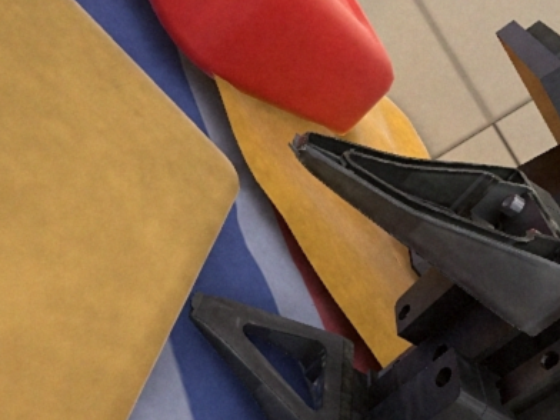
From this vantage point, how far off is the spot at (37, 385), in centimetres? 8.6
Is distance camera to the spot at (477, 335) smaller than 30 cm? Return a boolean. True
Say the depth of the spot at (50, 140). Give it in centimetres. 12.6
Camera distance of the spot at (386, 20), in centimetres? 73.5
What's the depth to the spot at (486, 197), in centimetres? 15.4
